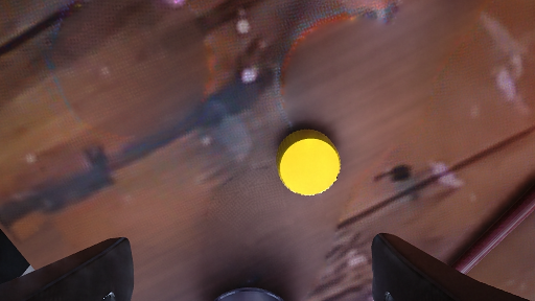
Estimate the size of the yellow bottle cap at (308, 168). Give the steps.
Physical size ≈ 3.2 cm
Edges: (308, 129), (308, 195)
Size in pixels = 195 − 129 = 66 px
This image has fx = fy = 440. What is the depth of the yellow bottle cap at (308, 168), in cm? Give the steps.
Depth = focal length × physical size / size in pixels = 440 × 3.2 / 66 = 21.3 cm
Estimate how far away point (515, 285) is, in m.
0.259
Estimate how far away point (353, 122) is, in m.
0.224
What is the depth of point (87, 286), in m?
0.084
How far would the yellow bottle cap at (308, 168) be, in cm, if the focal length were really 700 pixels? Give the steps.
Depth = focal length × physical size / size in pixels = 700 × 3.2 / 66 = 33.9 cm
